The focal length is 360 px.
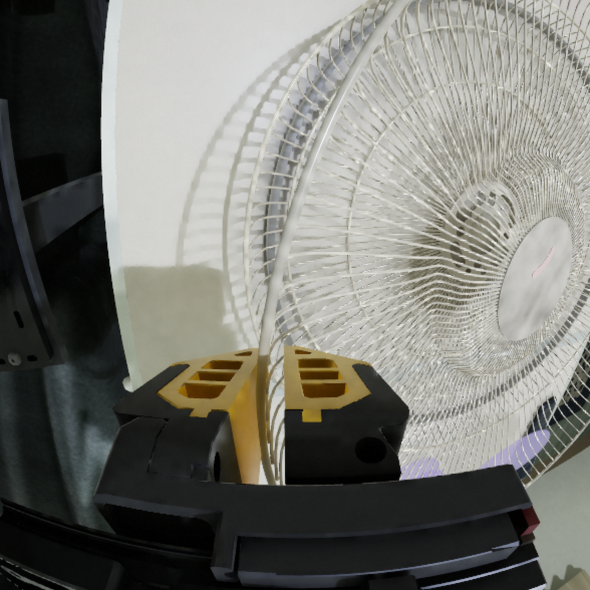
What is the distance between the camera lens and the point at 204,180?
0.235 metres

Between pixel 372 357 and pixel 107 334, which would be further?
pixel 107 334

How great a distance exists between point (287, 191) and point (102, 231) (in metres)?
0.460

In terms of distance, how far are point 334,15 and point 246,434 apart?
263 mm

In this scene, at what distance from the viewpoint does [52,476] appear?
50.8 centimetres

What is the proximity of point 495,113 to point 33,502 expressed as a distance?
97.1cm

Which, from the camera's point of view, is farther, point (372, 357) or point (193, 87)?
point (372, 357)

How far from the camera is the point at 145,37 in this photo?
0.183 metres

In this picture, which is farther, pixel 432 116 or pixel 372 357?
pixel 372 357

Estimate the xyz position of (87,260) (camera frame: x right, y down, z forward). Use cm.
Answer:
(-32.3, -5.2, 49.8)

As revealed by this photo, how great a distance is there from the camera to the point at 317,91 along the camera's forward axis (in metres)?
0.209

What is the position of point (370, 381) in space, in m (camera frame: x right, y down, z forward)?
(0.019, 0.022, 0.086)

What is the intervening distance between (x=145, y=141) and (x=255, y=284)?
0.133 metres

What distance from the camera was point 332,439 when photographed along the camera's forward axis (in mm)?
62

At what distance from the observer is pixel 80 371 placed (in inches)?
17.13

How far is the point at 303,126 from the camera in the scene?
0.766 feet

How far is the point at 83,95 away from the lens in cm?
45.7
